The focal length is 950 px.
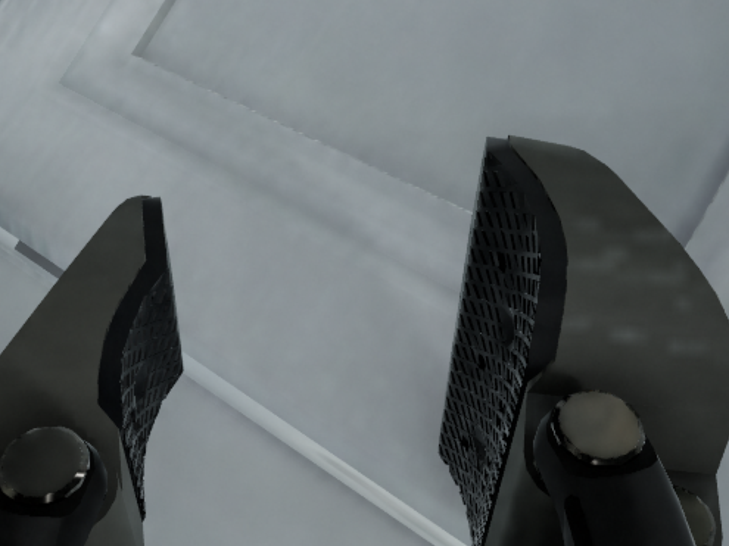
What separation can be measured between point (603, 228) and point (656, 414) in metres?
0.019

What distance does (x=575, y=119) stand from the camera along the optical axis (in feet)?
0.553

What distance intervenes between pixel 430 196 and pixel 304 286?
0.028 metres

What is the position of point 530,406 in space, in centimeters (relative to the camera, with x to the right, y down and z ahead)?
(1.6, 1.3, 9.1)

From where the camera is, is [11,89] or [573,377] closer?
[573,377]

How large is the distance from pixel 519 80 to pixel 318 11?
49mm

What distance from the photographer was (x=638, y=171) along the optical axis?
16.1cm

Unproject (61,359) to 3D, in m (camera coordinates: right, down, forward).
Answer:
(-0.033, 0.009, 0.102)

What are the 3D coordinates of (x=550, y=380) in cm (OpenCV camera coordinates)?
(1.8, 1.0, 9.1)

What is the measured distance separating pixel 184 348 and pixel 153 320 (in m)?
0.071

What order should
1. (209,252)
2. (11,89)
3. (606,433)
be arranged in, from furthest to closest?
1. (11,89)
2. (209,252)
3. (606,433)

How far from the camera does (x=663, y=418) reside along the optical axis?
9.2 cm

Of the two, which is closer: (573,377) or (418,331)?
(573,377)

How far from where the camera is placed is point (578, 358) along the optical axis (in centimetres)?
8.9

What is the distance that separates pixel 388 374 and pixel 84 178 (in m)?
0.085

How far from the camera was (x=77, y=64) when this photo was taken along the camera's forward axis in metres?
0.215

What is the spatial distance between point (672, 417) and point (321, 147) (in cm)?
10.8

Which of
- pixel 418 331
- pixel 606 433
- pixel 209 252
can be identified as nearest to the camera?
pixel 606 433

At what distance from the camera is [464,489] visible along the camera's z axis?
0.136m

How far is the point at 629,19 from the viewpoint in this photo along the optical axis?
0.170 m

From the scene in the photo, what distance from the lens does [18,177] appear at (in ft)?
0.691

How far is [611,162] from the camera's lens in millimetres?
164

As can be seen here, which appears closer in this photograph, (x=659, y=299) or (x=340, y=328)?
(x=659, y=299)
